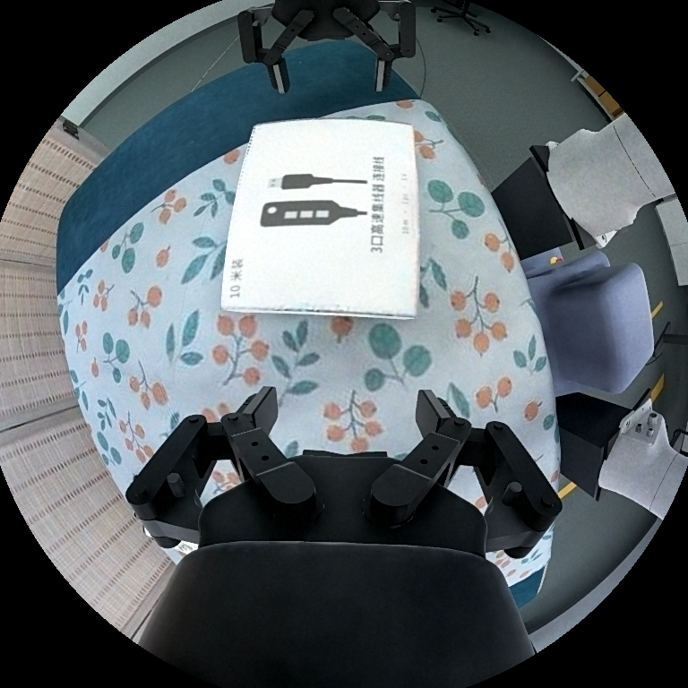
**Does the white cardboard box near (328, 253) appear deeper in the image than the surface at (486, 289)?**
no

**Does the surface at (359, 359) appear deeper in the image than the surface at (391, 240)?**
yes

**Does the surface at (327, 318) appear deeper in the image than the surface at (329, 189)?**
yes

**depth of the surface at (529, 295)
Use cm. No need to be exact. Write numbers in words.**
twenty-four centimetres

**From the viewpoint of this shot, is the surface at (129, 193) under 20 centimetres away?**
no

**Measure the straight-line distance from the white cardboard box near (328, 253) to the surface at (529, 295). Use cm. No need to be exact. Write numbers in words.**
twenty-four centimetres

